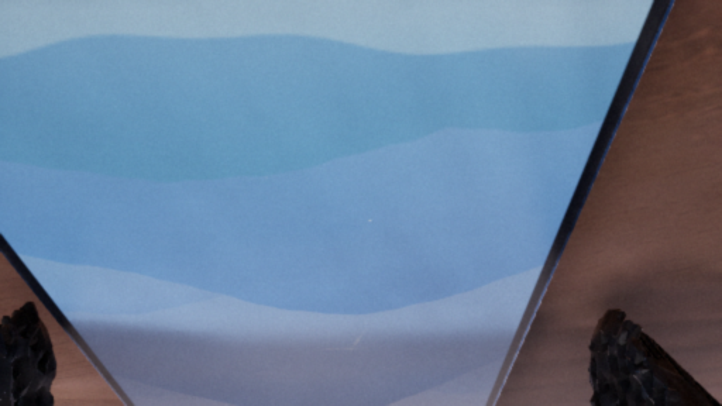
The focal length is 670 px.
Prompt: How far is the surface at (251, 370) from where the picture was taken? I need it in cm. Just the number.
Response: 12.1

Prompt: Is distance camera to the surface at (3, 300) smaller than 19 centimetres? True or false?
Response: true

Prompt: What distance is there between the surface at (308, 398) and the surface at (671, 99)? I need it in cm. Just the number.
Response: 8.7

Prompt: How far from the camera would you say the surface at (86, 279) is? I need it in cm. Just the number.
Response: 9.4

Prompt: Depth of the surface at (671, 99) from the viewer? I need it in cm. Just the number.
Response: 7.9

Prompt: Does the camera see the surface at (635, 271) from a shorter distance than the surface at (308, 398)? True or false?
Response: true

Prompt: Find the real distance, not the image one, between the surface at (251, 370) and the surface at (635, 271). I need it in cm. Just the number.
Response: 6.8

Prompt: Depth reading at the surface at (588, 233)? I need it in cm. Just the number.
Response: 10.2

